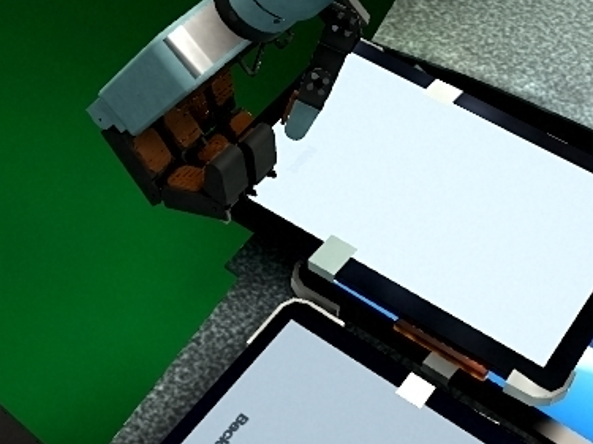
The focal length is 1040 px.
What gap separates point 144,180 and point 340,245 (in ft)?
0.38

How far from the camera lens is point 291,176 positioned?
2.014ft

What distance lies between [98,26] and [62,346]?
0.66m

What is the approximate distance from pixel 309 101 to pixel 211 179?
83 millimetres

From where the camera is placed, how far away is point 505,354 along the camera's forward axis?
541 mm

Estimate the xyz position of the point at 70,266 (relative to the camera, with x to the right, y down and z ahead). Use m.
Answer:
(-0.338, 0.066, 1.570)

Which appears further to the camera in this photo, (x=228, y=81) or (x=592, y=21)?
(x=592, y=21)

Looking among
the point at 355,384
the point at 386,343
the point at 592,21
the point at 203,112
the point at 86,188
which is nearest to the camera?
the point at 355,384

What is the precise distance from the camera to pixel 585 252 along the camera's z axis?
0.58 m

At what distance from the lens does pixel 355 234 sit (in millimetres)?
588

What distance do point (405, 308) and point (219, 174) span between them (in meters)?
0.12

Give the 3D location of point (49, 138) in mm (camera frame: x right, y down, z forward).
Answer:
(-403, -137, 1721)

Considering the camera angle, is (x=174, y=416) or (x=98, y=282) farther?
(x=98, y=282)

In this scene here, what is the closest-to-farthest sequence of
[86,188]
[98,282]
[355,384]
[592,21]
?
[355,384]
[592,21]
[98,282]
[86,188]

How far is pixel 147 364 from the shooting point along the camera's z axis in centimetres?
147.5

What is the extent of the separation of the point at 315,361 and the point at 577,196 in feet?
0.61

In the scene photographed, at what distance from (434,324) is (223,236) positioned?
1.08 metres

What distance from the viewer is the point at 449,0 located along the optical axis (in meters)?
0.77

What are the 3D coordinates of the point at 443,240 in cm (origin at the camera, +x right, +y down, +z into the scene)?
(8.4, 1.1, 58.5)

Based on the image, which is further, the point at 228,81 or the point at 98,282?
the point at 98,282

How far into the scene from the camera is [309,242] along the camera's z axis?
58.5cm

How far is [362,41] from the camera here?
2.240ft

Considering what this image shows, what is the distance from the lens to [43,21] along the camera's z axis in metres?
1.89
